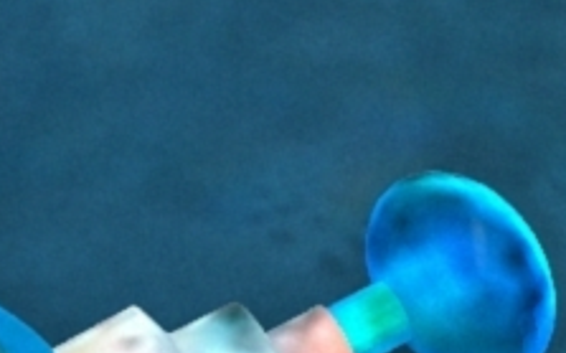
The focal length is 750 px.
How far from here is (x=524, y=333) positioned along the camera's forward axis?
9.1 cm

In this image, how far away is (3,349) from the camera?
0.077 meters

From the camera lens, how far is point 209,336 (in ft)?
0.296

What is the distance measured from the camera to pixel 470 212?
9.3 centimetres

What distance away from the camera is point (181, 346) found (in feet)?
0.294

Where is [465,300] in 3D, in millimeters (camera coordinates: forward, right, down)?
(90, 22, 15)

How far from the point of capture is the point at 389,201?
0.101m

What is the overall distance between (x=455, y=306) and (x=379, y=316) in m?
0.011

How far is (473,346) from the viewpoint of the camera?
0.092m

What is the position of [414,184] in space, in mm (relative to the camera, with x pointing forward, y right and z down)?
(100, 18, 1)

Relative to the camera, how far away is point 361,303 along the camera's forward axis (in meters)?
0.098

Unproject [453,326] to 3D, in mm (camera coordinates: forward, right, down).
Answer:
(92, 21, 19)

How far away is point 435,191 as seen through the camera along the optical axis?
9.6 centimetres
